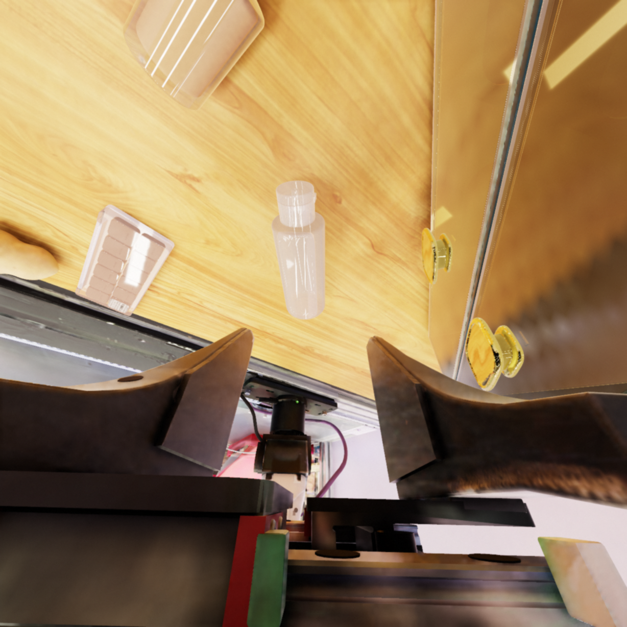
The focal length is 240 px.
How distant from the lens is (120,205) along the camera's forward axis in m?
0.191

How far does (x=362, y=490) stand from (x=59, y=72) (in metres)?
0.801

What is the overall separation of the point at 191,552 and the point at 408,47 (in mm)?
201

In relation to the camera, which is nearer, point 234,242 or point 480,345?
point 480,345

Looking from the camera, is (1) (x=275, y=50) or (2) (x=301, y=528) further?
(1) (x=275, y=50)

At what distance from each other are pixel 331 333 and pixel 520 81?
269mm

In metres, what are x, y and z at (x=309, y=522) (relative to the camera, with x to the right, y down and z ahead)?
(-0.001, 0.073, 0.083)

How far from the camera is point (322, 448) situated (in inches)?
29.43

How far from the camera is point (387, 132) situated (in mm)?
152

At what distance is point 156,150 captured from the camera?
162 millimetres

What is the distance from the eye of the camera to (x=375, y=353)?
0.128 metres

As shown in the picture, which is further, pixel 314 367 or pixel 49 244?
pixel 314 367

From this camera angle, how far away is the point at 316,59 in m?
0.128

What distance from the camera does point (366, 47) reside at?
0.124 metres

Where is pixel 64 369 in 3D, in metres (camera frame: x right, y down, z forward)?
(-0.422, 0.094, 0.402)

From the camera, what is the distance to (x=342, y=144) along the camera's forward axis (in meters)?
0.157

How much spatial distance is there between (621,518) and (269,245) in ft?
1.810
